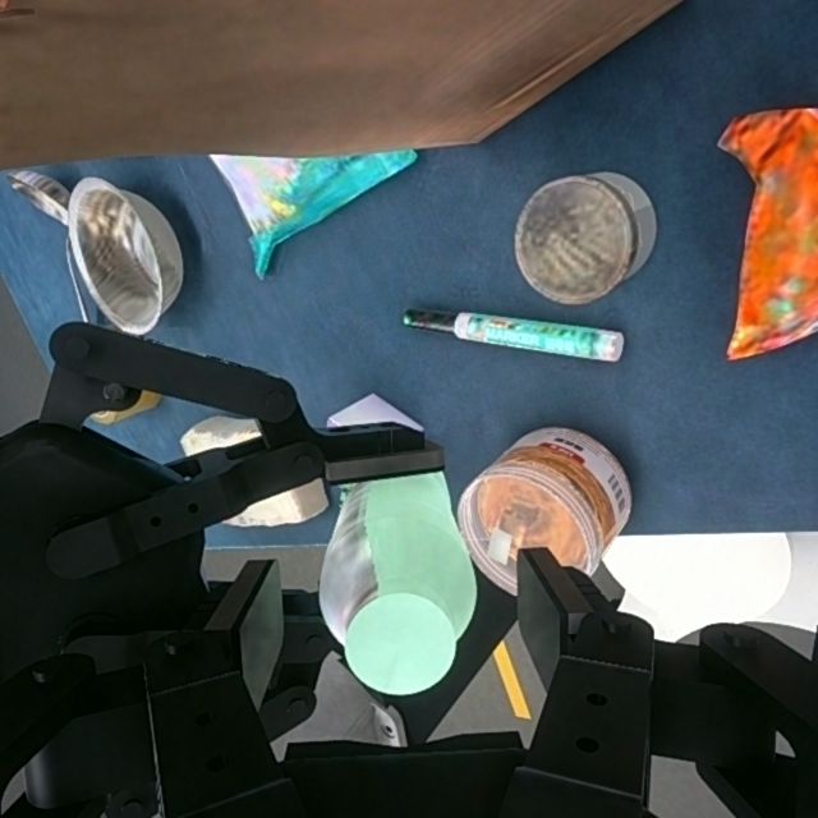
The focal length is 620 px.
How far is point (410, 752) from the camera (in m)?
0.080
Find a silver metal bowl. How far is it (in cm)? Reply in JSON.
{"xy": [122, 239], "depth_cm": 58.0}
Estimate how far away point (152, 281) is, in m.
0.586
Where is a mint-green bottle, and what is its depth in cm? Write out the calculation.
Pixel: (362, 536)
Opposite edges: (323, 562), (468, 555)
Size in pixels = sqrt((468 - 323)**2 + (562 - 555)**2) = 145 px
Physical size ~ 3.4 cm
Distance = focal length * physical size / size in pixels = 620 * 3.4 / 145 = 14.5 cm
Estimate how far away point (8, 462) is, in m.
0.143
